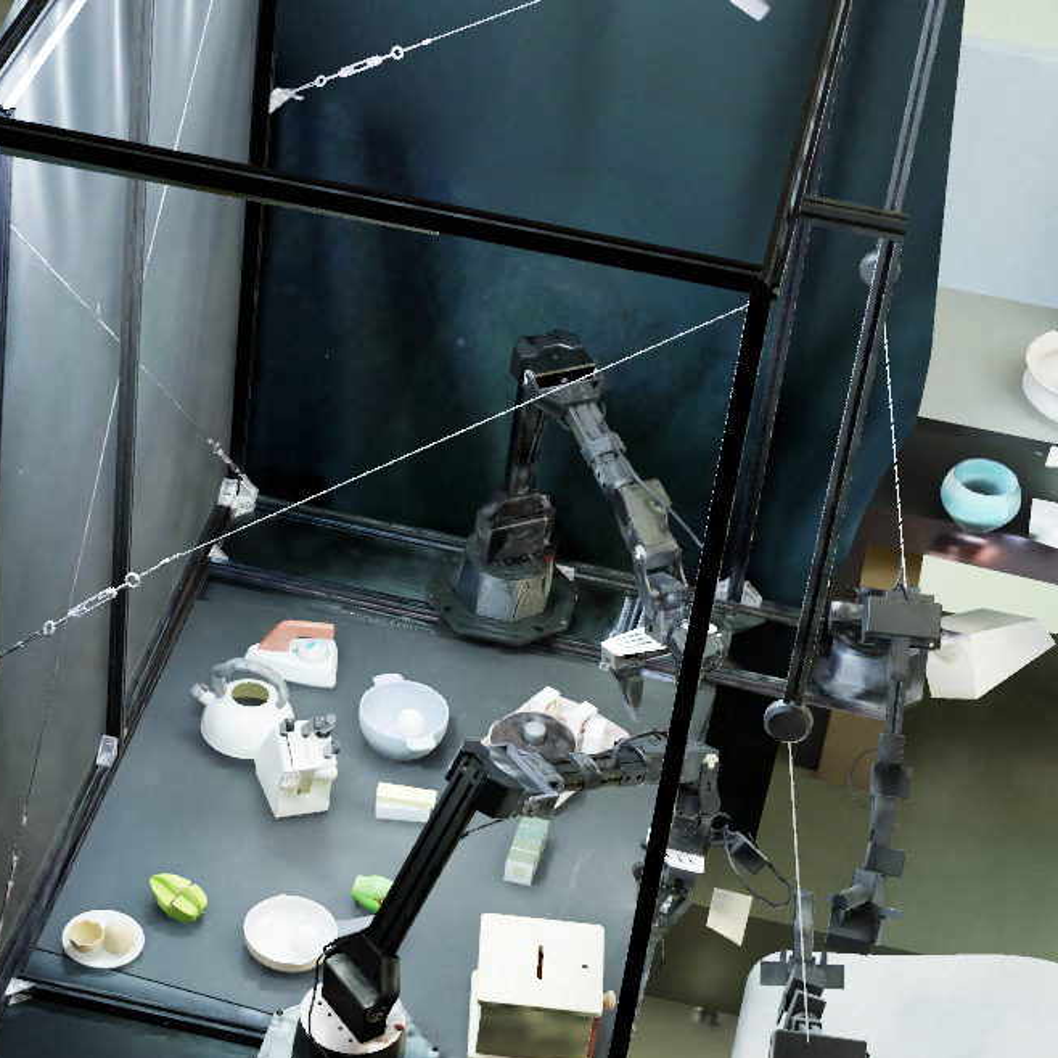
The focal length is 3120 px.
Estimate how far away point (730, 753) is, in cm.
470.3
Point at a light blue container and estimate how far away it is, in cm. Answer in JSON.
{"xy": [989, 489], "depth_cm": 473.5}
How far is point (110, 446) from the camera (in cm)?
377.4
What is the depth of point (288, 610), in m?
4.390
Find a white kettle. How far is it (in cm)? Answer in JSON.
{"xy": [224, 717], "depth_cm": 410.7}
